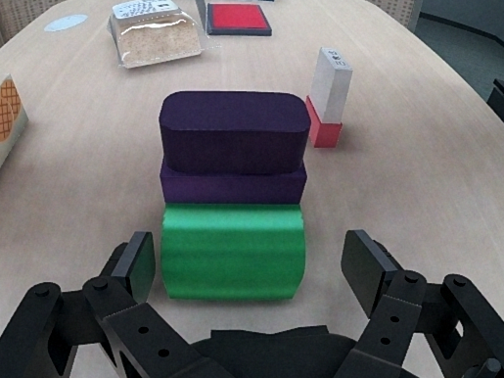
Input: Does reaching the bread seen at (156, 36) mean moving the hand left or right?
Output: Left.
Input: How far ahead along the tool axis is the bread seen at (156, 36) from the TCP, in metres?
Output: Approx. 0.197 metres.
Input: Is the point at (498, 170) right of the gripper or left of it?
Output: Right.
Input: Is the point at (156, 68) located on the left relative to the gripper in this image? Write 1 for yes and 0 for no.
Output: 1
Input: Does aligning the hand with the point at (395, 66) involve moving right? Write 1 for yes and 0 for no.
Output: 1
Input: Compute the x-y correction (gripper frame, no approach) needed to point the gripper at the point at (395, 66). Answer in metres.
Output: Right 0.205 metres, up 0.105 metres.
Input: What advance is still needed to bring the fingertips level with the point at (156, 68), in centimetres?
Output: Approx. 20.7 centimetres.
